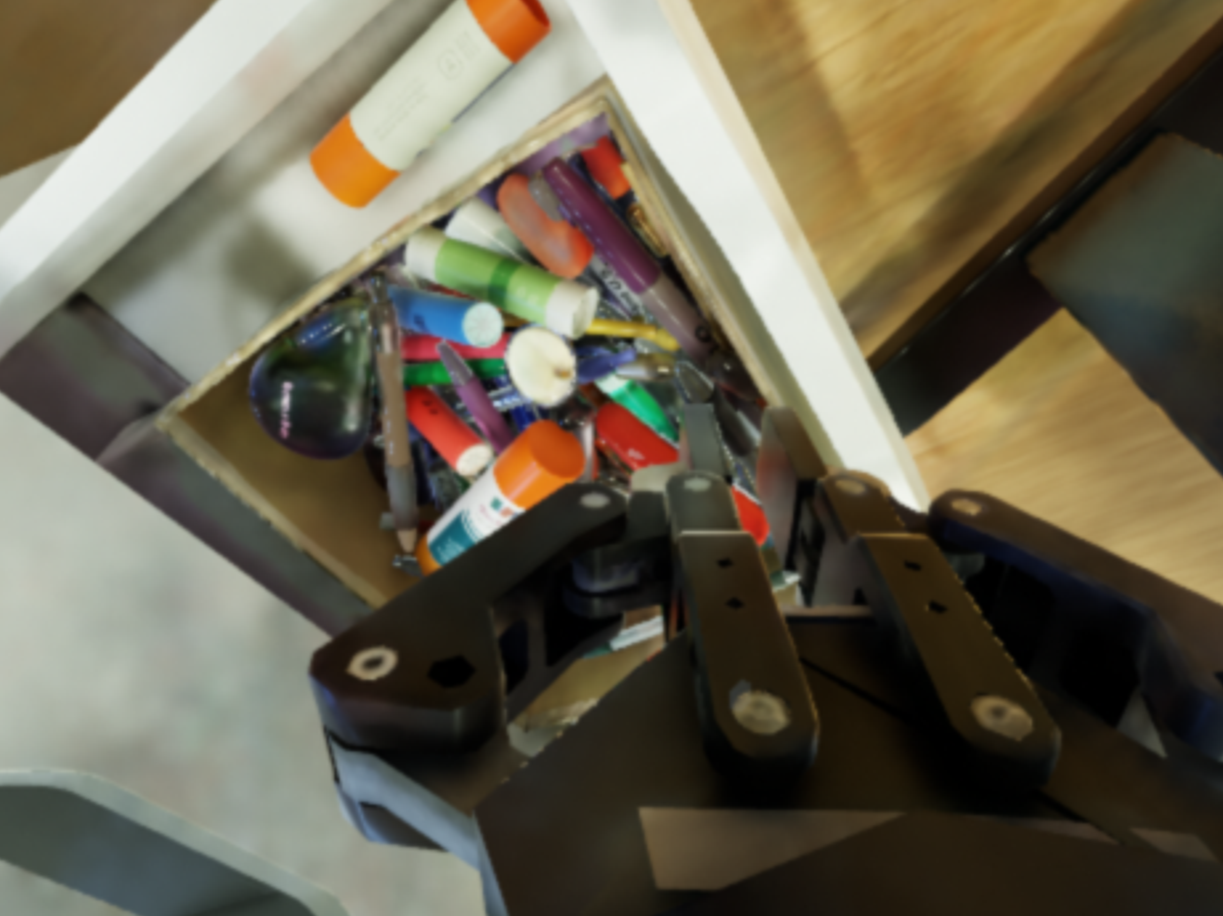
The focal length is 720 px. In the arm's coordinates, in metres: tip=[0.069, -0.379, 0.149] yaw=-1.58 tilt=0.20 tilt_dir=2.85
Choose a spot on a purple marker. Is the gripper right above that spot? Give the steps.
Purple marker: pixel (677, 319)
Where the gripper would land: (719, 322)
Gap right in the image ≈ -0.012 m
Gap up in the image ≈ -0.016 m
Image right, in the arm's axes = (cos(yaw), sin(yaw)) = (cos(-1.58), sin(-1.58)) = (-0.009, -1.000)
Image up, in the arm's axes = (-sin(yaw), cos(yaw)) = (1.000, -0.009)
Move = gap right × image right + gap up × image up = -0.012 × (-0.009, -1.000) + (-0.016) × (1.000, -0.009) = (-0.016, 0.012) m
Goal = tip + move = (0.069, -0.379) + (-0.016, 0.012) = (0.053, -0.367) m
Distance to move = √((-0.016)² + 0.012²) = 0.02000 m
Lined up (within 0.02 m)? 0.02000 ≥ 0.02, so no
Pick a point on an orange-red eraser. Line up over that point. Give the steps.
Orange-red eraser: pixel (529, 219)
Where the gripper would land: (719, 322)
Gap right in the image ≈ -0.067 m
Gap up in the image ≈ 0.012 m
Image right, in the arm's axes = (cos(yaw), sin(yaw)) = (cos(-1.58), sin(-1.58)) = (-0.009, -1.000)
Image up, in the arm's axes = (-sin(yaw), cos(yaw)) = (1.000, -0.009)
Move = gap right × image right + gap up × image up = -0.067 × (-0.009, -1.000) + 0.012 × (1.000, -0.009) = (0.013, 0.067) m
Goal = tip + move = (0.069, -0.379) + (0.013, 0.067) = (0.082, -0.312) m
Distance to move = √(0.013² + 0.067²) = 0.068 m
Lined up to begin with (within 0.02 m)? 0.068 ≥ 0.02, so no
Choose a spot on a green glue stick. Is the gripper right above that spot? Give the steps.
Green glue stick: pixel (449, 266)
Where the gripper would land: (719, 322)
Gap right in the image ≈ -0.098 m
Gap up in the image ≈ -0.007 m (measured in the arm's xy plane; from this camera angle, the point appears above the landing spot)
Image right, in the arm's axes = (cos(yaw), sin(yaw)) = (cos(-1.58), sin(-1.58)) = (-0.009, -1.000)
Image up, in the arm's axes = (-sin(yaw), cos(yaw)) = (1.000, -0.009)
Move = gap right × image right + gap up × image up = -0.098 × (-0.009, -1.000) + (-0.007) × (1.000, -0.009) = (-0.006, 0.098) m
Goal = tip + move = (0.069, -0.379) + (-0.006, 0.098) = (0.063, -0.281) m
Distance to move = √((-0.006)² + 0.098²) = 0.098 m
Lined up (within 0.02 m)? 0.098 ≥ 0.02, so no
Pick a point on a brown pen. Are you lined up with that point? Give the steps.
Brown pen: pixel (383, 341)
Where the gripper would land: (719, 322)
Gap right in the image ≈ -0.118 m
Gap up in the image ≈ -0.024 m
Image right, in the arm's axes = (cos(yaw), sin(yaw)) = (cos(-1.58), sin(-1.58)) = (-0.009, -1.000)
Image up, in the arm's axes = (-sin(yaw), cos(yaw)) = (1.000, -0.009)
Move = gap right × image right + gap up × image up = -0.118 × (-0.009, -1.000) + (-0.024) × (1.000, -0.009) = (-0.023, 0.118) m
Goal = tip + move = (0.069, -0.379) + (-0.023, 0.118) = (0.046, -0.261) m
Distance to move = √((-0.023)² + 0.118²) = 0.120 m
Lined up (within 0.02 m)? 0.120 ≥ 0.02, so no
